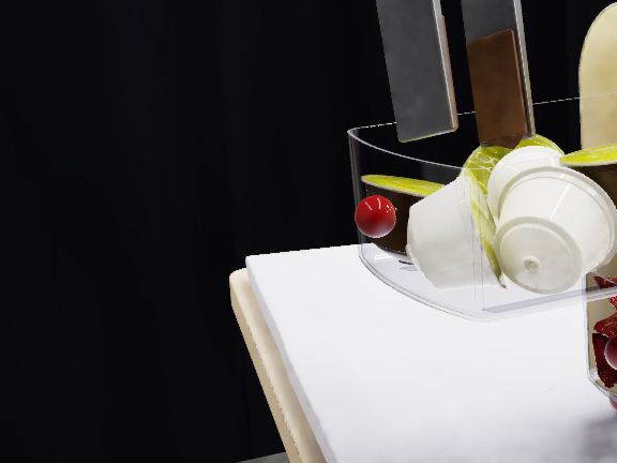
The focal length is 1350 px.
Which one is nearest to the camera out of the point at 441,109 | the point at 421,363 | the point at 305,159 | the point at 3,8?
the point at 441,109

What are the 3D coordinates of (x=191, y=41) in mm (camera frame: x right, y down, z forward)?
(-173, -280, 1987)

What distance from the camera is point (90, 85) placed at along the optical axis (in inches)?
76.68

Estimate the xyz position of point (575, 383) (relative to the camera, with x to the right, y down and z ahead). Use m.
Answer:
(0.145, 0.082, 0.730)

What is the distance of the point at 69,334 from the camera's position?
202.1cm

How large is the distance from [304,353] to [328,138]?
4.189 feet

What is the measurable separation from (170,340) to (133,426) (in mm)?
142

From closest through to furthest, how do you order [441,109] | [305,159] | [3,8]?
[441,109] → [3,8] → [305,159]

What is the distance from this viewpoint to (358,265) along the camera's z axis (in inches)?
39.35

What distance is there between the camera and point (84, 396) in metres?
2.033

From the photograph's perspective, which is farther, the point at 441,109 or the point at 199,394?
the point at 199,394

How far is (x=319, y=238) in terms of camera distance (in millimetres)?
2097

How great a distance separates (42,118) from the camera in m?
1.974

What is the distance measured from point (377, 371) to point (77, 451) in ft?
4.415

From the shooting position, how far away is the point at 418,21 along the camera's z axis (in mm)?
550

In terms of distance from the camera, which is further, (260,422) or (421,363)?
(260,422)

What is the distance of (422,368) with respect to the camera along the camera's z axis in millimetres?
771

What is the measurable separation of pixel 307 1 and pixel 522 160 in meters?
1.475

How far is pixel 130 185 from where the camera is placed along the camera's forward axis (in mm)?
1977

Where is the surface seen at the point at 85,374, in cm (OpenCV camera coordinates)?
(-33.6, 21.5, 203.3)

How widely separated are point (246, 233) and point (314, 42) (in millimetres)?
306

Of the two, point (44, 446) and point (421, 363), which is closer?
point (421, 363)

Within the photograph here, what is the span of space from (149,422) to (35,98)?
517 millimetres
